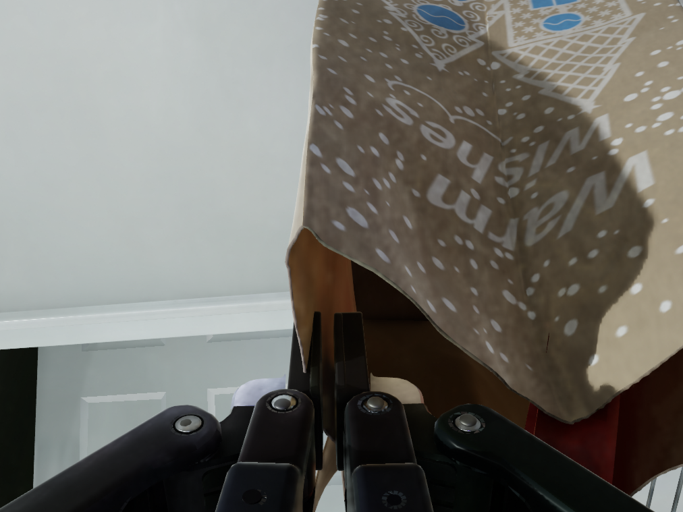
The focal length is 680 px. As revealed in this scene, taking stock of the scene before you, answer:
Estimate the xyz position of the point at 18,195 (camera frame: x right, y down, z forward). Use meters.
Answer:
(-0.357, -0.067, 0.754)

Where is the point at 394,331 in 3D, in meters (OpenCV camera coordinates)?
(0.045, 0.064, 0.573)

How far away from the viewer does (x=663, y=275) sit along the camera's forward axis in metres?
0.16

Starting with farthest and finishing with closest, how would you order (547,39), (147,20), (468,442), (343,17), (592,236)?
(147,20)
(547,39)
(343,17)
(592,236)
(468,442)

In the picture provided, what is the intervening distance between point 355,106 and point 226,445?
11.2cm

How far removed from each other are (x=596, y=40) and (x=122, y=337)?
0.75 metres

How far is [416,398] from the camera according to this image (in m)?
0.15

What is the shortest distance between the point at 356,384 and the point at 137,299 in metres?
0.76

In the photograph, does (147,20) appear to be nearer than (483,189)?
No

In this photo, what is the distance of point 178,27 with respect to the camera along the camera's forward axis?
2.069 ft

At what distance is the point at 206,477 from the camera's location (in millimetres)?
128

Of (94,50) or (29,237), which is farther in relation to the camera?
(29,237)

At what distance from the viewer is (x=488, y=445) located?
0.12 m

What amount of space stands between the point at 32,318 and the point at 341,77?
30.10 inches

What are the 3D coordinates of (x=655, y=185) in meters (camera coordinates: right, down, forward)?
(0.089, -0.020, 0.193)

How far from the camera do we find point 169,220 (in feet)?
2.56

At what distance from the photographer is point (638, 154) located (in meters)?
0.21

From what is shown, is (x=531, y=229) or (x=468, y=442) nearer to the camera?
(x=468, y=442)

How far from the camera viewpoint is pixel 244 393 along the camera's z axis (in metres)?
0.15

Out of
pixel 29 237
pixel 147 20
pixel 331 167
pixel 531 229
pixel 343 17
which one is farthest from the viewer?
pixel 29 237

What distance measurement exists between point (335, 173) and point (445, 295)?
0.131ft

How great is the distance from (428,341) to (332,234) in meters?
0.43

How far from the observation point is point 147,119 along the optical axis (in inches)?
27.29
